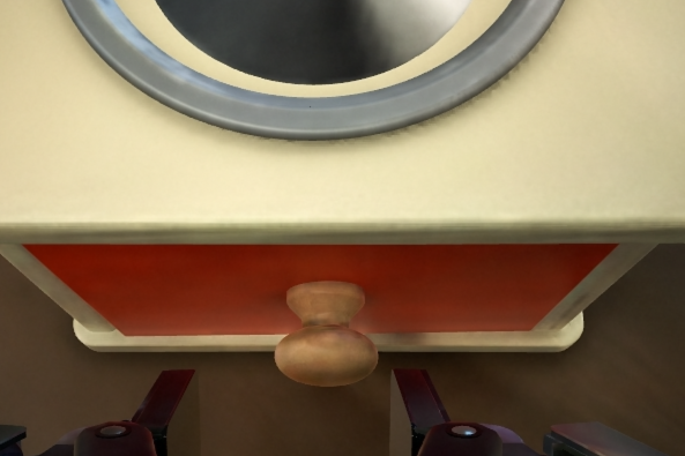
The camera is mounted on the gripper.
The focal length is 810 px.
The left-right offset of the spot at (627,300) with respect to the end effector is 9.7 centimetres to the right.
The spot at (619,371) sits 11.0 centimetres from the gripper's fingertips.
Centering the tool tip on the spot at (602,375) calls for a sideways translation of 8.7 centimetres to the right.
The approach-axis offset between the TCP and the spot at (627,300) is 6.9 centimetres.
In camera coordinates, the spot at (602,375) has a depth of 23.5 centimetres.
